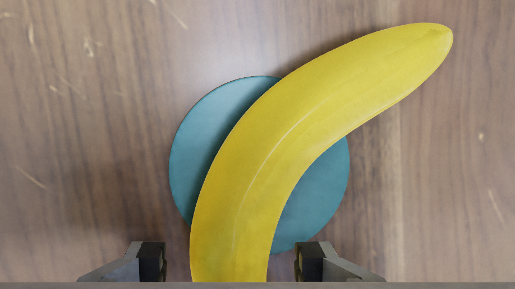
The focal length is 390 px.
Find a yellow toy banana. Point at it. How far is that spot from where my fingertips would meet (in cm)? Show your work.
Where the fingertips would meet: at (230, 255), depth ≈ 17.4 cm
Yellow toy banana: at (393, 65), depth ≈ 15.0 cm
Ahead = object depth - fingertip depth = 15.0 - 17.4 = -2.4 cm
Right of the fingertips ≈ 6.2 cm
Down from the fingertips ≈ -8.1 cm
Straight-line distance = √(ahead² + right² + down²) = √((-2.4)² + 6.2² + (-8.1)²) = 10.5 cm
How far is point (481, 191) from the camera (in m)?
0.207
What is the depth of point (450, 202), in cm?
20.5
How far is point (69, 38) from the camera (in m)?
0.172
